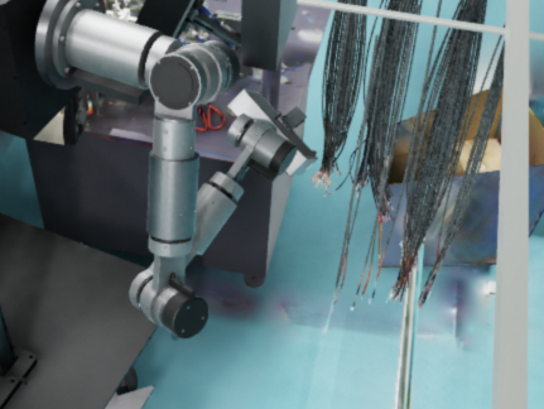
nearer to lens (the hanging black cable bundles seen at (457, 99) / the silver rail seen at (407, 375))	The hanging black cable bundles.
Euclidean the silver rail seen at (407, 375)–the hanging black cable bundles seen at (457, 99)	0.67 m.
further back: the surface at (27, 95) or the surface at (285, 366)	The surface at (285, 366).
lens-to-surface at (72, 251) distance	1.84 m.
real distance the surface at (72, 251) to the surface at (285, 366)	0.58 m.
